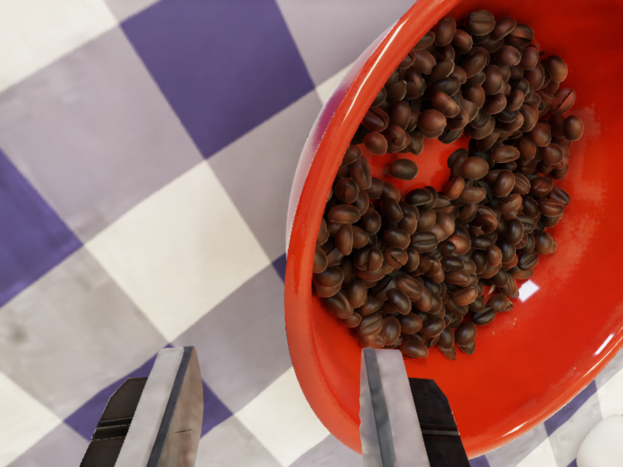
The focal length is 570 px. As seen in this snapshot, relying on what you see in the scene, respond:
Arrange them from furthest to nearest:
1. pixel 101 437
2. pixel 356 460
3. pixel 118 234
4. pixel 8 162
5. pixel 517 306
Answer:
pixel 356 460 → pixel 517 306 → pixel 118 234 → pixel 8 162 → pixel 101 437

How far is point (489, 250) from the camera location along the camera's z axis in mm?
207

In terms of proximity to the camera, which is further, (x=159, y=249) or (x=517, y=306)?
(x=517, y=306)

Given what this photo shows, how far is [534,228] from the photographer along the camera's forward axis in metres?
0.221

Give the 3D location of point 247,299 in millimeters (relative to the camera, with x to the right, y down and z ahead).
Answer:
(-21, 22, 192)

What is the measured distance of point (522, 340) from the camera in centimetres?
22.2

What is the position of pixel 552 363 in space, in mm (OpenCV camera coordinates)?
(90, 49, 214)

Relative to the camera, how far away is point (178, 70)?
0.152 meters

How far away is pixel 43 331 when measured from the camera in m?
0.162

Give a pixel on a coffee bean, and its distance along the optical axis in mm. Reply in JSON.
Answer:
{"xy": [470, 90], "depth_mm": 177}

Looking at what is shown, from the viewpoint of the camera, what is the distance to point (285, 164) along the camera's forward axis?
0.178 m

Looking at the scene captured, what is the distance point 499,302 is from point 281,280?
3.54 inches

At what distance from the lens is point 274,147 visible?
174mm

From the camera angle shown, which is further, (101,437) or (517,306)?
(517,306)

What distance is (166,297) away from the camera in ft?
0.579

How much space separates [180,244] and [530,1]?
0.424ft

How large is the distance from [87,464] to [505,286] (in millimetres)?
179

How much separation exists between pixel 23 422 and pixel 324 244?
10.5 centimetres
